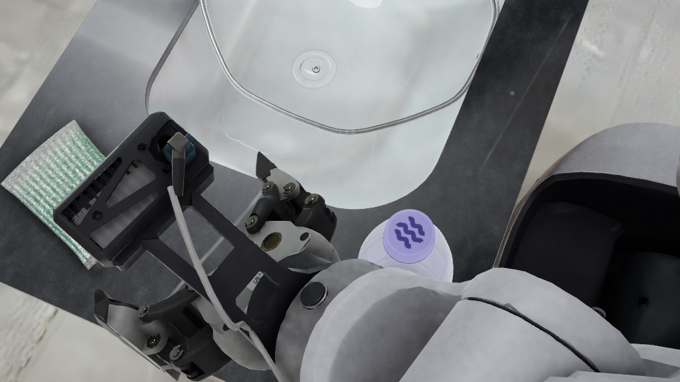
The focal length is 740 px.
The range from the camera to the surface at [193, 363] is 389mm.
Of the two, the surface at [568, 212] and the surface at [170, 133], the one nearest the camera is the surface at [170, 133].
Of the surface at [125, 73] and the surface at [677, 212], the more remote from the camera is the surface at [677, 212].
